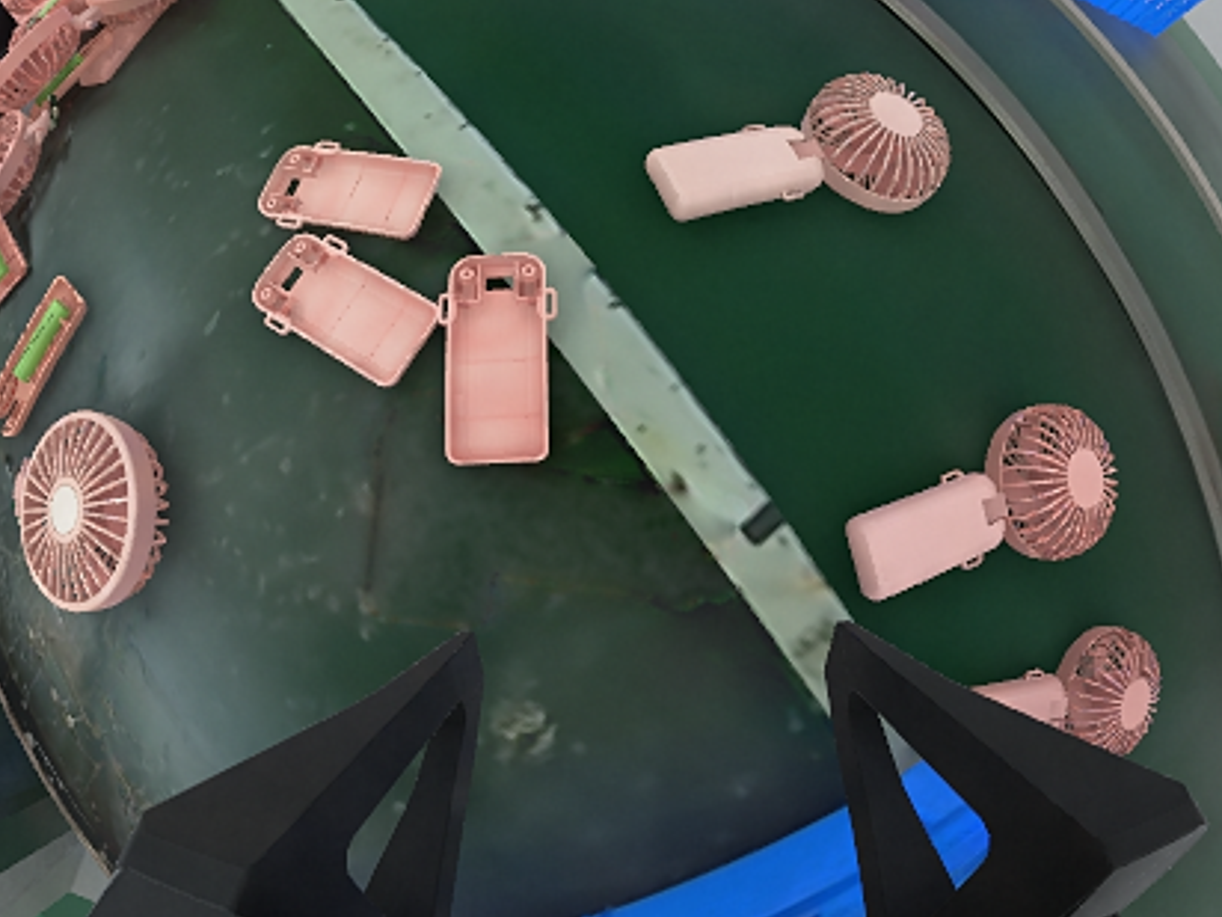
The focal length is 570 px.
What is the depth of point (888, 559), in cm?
24.9
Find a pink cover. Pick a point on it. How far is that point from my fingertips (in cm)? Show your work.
Where the fingertips would meet: at (654, 654), depth: about 11.3 cm
Pink cover: at (487, 396), depth: about 23.4 cm
Forward = object depth - fingertip depth = 23.4 - 11.3 = 12.1 cm
Right of the fingertips: about -6.6 cm
Down from the fingertips: about -7.9 cm
Total distance = sqrt(forward^2 + right^2 + down^2) = sqrt(12.1^2 + (-6.6)^2 + (-7.9)^2) = 15.9 cm
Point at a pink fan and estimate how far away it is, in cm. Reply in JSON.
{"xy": [900, 544], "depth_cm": 25.0}
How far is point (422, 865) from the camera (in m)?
0.083
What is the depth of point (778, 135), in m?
0.254
